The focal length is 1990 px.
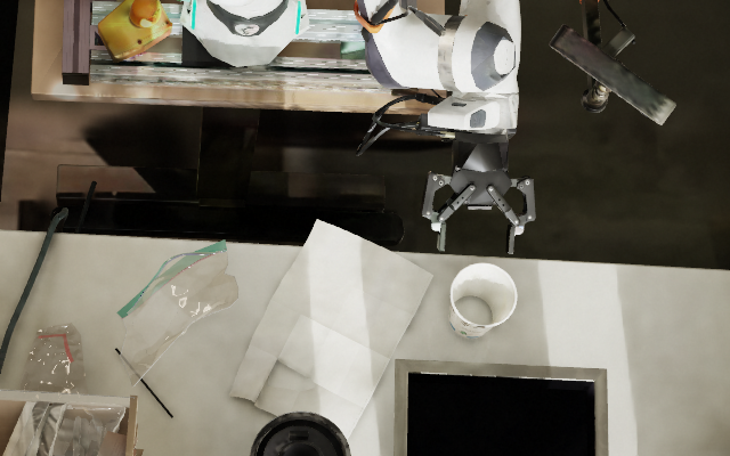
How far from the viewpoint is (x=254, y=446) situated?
232.6 centimetres

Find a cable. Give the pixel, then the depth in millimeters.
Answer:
[56, 221], 2685 millimeters

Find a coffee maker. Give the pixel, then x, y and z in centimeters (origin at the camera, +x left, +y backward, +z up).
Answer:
(338,447), at (3.2, -234.7, -25.9)

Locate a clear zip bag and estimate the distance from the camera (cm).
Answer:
(201, 284), 261.5 cm

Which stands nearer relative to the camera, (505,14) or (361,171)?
(505,14)

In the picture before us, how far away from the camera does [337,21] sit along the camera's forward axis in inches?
115.14

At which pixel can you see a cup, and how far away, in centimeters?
(488, 294), 269.1 centimeters

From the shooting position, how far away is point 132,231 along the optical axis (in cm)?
350.5

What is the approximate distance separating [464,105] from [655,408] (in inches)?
19.63

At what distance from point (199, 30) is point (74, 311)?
46.5 cm

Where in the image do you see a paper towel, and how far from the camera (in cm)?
[318, 328], 267.9 cm

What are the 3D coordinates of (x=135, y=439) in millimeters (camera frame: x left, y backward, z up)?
(262, -2272, -241)

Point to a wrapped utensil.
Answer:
(16, 452)

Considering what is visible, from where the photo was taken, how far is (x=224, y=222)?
351.9 centimetres

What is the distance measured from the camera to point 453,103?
2579 mm

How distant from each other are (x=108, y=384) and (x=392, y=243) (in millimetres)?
1016

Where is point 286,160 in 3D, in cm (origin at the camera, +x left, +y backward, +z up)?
(14.5, -368.9, 12.6)

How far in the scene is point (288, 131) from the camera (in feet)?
12.163

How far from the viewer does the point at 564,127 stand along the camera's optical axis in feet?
12.367

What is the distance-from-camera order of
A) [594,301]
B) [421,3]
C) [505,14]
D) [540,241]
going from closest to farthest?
[505,14] → [594,301] → [421,3] → [540,241]

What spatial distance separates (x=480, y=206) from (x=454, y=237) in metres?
1.043

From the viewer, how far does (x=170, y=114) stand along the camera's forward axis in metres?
3.693

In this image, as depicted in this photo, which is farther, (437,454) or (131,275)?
(437,454)
